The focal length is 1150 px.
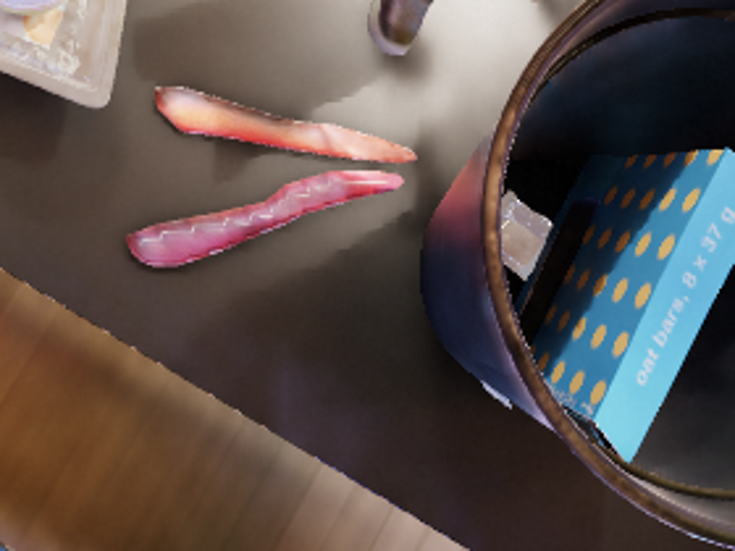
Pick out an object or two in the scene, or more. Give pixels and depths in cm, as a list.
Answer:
- reddish-pink strip (250, 224): 74.8 cm

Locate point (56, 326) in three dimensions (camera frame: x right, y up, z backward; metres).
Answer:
(-0.399, -0.065, -1.446)

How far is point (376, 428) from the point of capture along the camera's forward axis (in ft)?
2.523

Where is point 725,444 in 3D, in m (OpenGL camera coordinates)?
(0.196, -0.092, -0.658)

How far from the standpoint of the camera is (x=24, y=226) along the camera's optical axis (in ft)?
2.353

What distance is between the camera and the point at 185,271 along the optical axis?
74.2cm

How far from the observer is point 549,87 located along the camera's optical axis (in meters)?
0.645

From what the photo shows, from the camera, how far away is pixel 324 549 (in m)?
1.519

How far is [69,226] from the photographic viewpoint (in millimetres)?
725

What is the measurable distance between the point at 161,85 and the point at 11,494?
0.843 meters

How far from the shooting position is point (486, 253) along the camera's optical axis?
0.506 metres

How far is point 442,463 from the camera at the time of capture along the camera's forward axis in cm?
77.9
